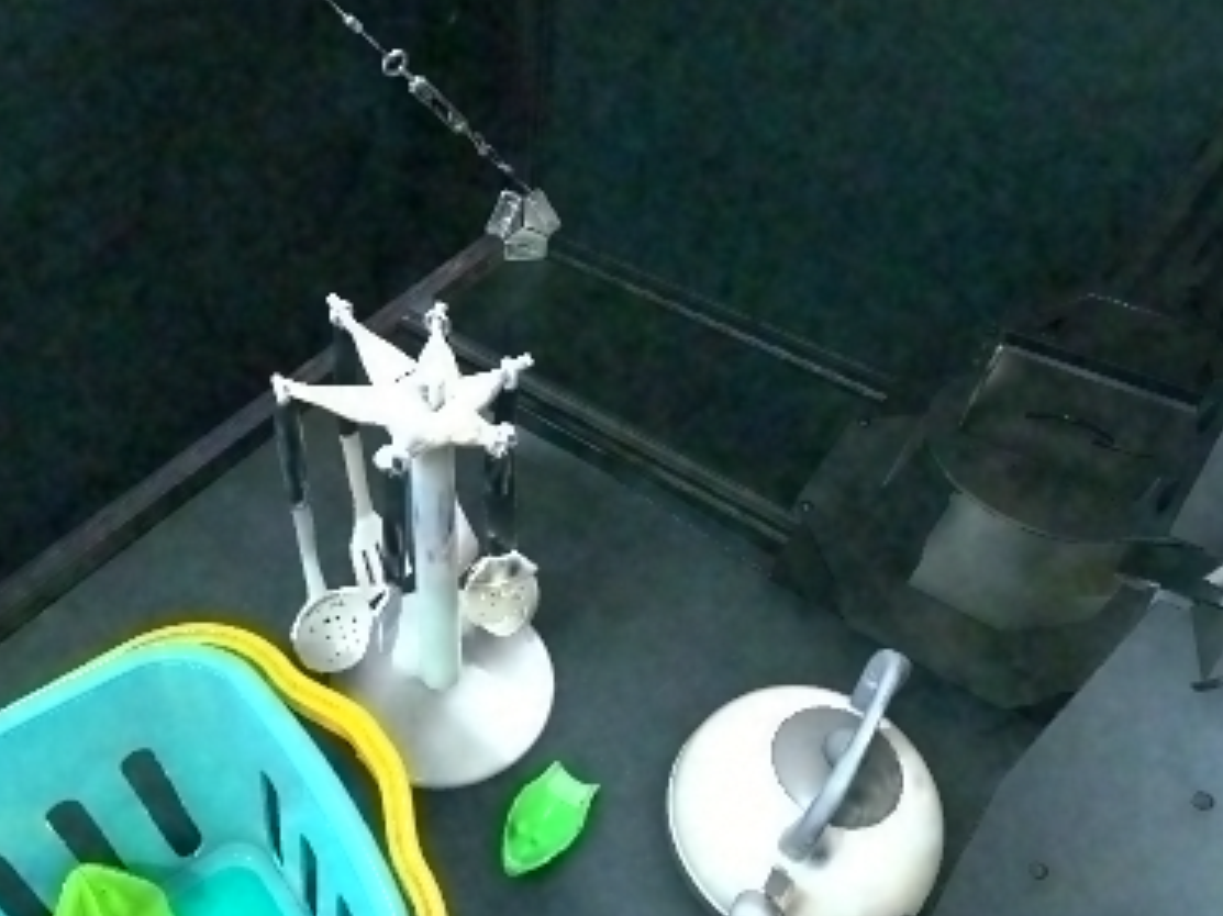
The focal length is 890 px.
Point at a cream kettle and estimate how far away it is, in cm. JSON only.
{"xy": [838, 907], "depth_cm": 37.5}
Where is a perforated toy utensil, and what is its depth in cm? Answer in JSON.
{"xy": [509, 591], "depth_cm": 40.1}
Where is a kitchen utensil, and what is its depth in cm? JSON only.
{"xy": [393, 604], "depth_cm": 38.0}
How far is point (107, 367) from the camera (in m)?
0.50
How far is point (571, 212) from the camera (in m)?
0.75
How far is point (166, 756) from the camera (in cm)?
37.8
